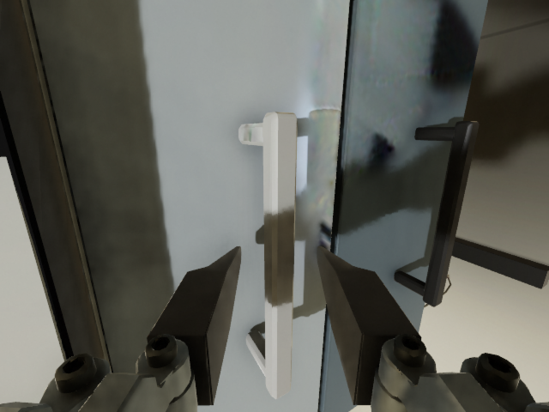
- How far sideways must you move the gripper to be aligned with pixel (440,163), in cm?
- right 12.3 centimetres
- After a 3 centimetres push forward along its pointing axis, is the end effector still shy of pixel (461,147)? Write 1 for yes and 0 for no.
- 1
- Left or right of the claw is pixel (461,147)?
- right
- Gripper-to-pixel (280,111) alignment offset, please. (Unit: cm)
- right 0.1 centimetres / up 6.1 centimetres
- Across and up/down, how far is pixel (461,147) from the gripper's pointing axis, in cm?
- right 10.4 centimetres / up 4.3 centimetres
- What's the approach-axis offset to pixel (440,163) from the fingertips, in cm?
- approximately 9.0 centimetres
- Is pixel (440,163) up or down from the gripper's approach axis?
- up
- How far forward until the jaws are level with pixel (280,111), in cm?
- approximately 1.9 centimetres
